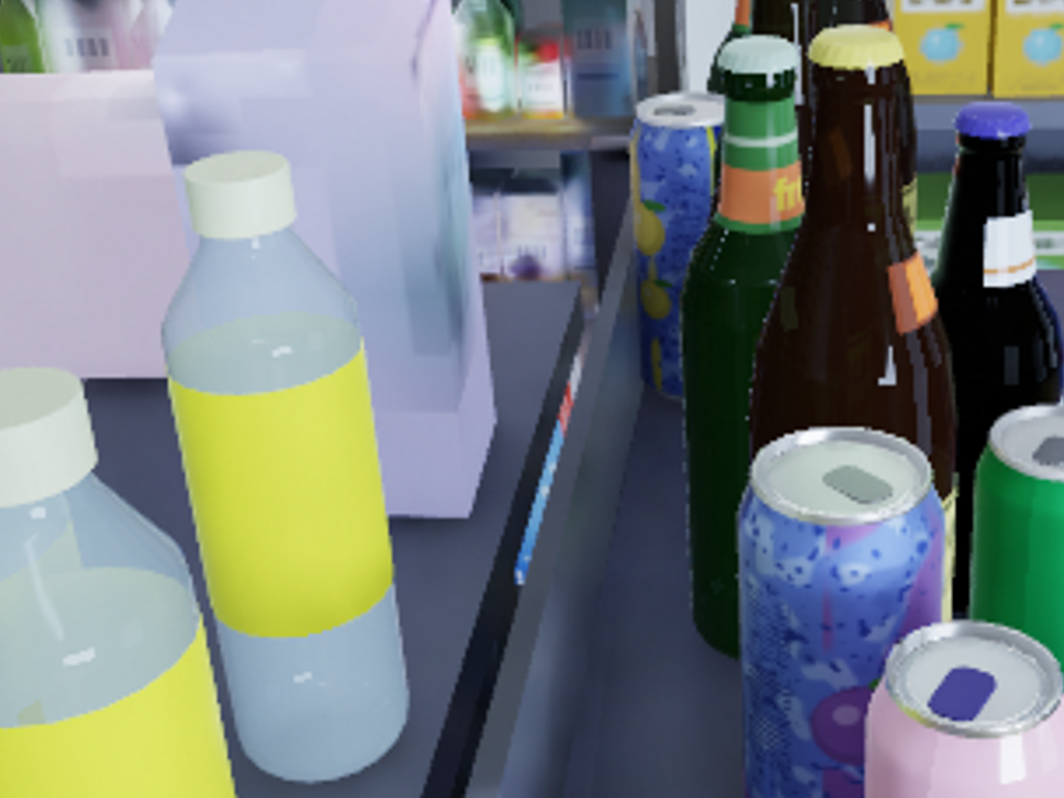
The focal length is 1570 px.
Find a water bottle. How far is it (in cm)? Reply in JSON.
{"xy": [292, 442], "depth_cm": 54.7}
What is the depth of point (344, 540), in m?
0.573
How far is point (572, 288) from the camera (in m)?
1.063
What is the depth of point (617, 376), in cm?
80.4
